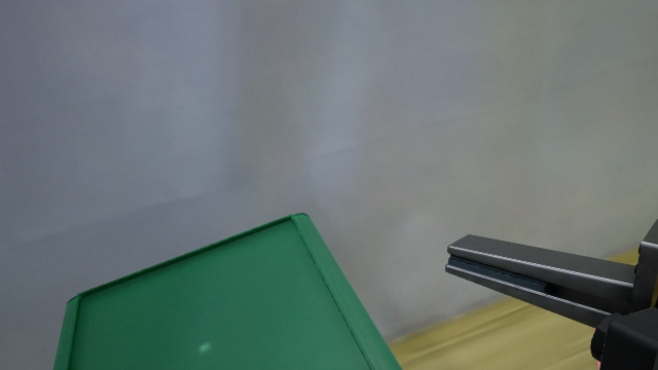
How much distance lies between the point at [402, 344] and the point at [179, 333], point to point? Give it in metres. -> 0.289m
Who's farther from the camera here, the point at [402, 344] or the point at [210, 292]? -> the point at [402, 344]
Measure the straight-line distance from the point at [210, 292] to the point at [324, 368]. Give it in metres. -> 0.103m
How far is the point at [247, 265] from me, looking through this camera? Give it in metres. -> 0.335m
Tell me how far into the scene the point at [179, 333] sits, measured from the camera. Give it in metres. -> 0.295m
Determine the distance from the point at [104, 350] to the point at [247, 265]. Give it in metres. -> 0.099m
